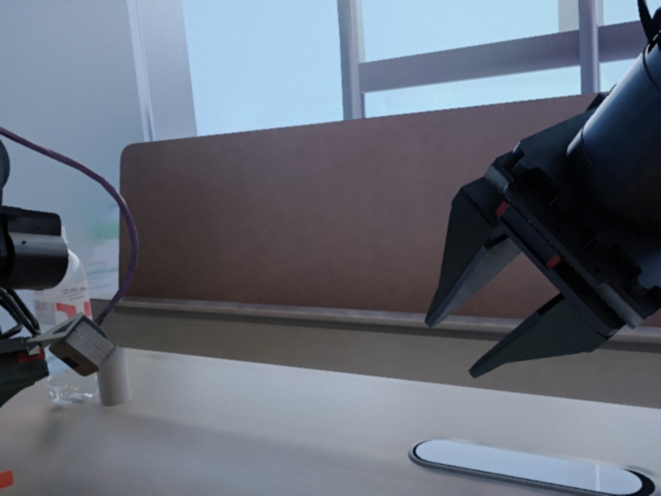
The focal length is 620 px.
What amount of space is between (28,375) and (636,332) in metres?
0.472

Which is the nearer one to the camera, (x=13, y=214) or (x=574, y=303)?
(x=574, y=303)

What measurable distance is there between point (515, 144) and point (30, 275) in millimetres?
432

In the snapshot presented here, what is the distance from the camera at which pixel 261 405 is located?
28.63 inches

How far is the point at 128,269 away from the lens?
559 millimetres

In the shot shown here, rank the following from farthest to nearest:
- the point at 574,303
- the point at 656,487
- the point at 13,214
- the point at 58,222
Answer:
the point at 58,222 > the point at 13,214 > the point at 656,487 > the point at 574,303

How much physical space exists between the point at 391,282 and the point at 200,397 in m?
0.320

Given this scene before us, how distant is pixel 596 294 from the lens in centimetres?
22.9

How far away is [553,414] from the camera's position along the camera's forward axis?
643 millimetres

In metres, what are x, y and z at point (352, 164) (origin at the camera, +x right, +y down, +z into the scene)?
(0.021, -0.079, 0.587)

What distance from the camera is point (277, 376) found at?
2.681ft

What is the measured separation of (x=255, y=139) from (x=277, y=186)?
0.178ft

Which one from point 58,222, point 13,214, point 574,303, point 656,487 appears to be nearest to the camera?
point 574,303

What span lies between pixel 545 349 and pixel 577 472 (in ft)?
1.102

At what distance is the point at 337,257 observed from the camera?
0.611 metres

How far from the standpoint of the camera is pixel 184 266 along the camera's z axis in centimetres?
71.0

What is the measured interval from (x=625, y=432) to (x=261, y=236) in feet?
1.336

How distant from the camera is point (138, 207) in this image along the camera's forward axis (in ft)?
2.390

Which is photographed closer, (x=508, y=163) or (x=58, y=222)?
(x=508, y=163)

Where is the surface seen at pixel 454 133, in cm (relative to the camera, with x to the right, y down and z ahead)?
(10.8, -9.9, 53.5)

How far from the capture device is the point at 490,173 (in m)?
0.246

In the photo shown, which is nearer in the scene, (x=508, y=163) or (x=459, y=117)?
(x=508, y=163)

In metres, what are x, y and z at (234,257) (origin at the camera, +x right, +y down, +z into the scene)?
(-0.104, 0.010, 0.673)
